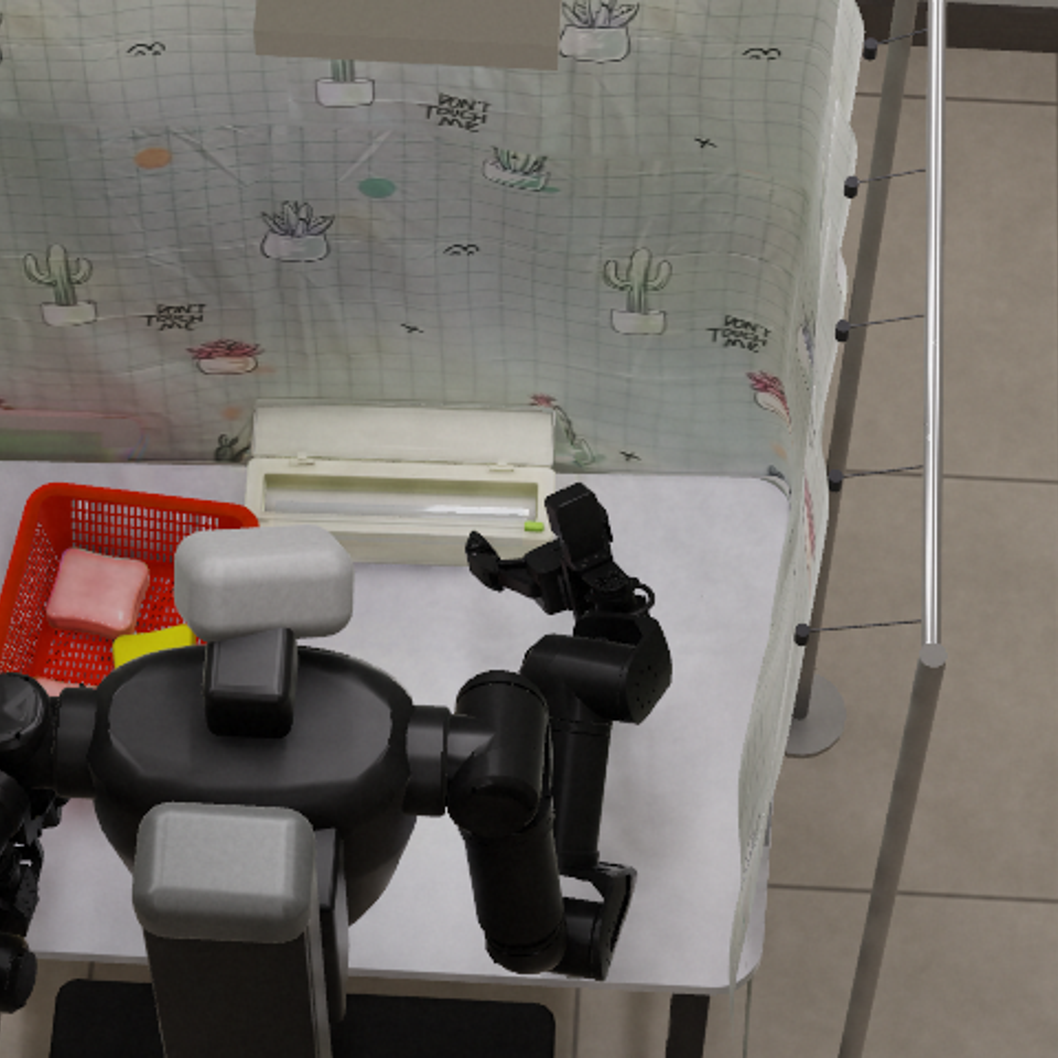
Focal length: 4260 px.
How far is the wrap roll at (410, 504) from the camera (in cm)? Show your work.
Actual span ≈ 29.5 cm
Edge pixels: (264, 499), (535, 509)
Span in pixels = √((535 - 264)² + (509 - 499)²) = 271 px
Distance from the camera = focal length · actual span / span in pixels = 4260 · 29.5 / 271 = 463.7 cm
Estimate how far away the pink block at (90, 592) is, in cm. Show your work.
Actual span ≈ 9.8 cm
Edge pixels: (53, 585), (140, 603)
Span in pixels = √((140 - 53)² + (603 - 585)²) = 89 px
Distance from the camera = focal length · actual span / span in pixels = 4260 · 9.8 / 89 = 469.1 cm
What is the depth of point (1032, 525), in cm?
556.1
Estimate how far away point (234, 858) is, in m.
3.681
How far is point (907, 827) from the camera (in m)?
3.602
